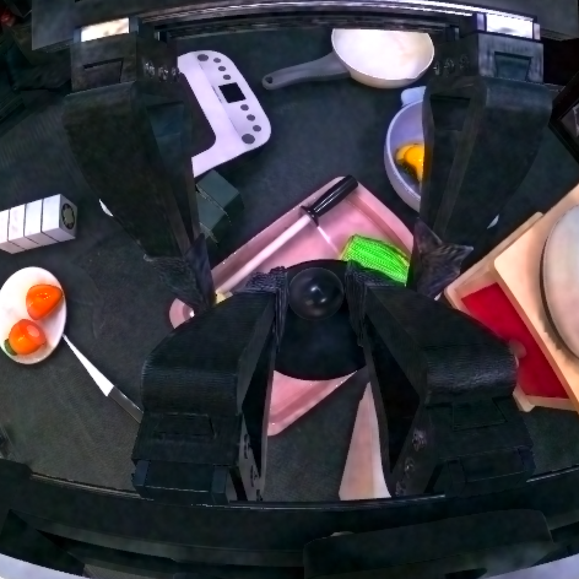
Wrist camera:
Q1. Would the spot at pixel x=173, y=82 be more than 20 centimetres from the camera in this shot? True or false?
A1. false

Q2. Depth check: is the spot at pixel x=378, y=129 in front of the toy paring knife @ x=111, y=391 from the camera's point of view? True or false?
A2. false

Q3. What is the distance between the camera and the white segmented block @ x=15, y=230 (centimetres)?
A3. Depth: 34.1 centimetres.

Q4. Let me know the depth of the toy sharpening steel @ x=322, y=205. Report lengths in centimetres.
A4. Estimated at 35.0 centimetres.

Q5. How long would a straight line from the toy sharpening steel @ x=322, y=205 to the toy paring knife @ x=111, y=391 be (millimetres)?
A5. Around 256 millimetres, point to point.

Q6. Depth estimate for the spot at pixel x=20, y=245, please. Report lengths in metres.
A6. I'd say 0.360 metres.

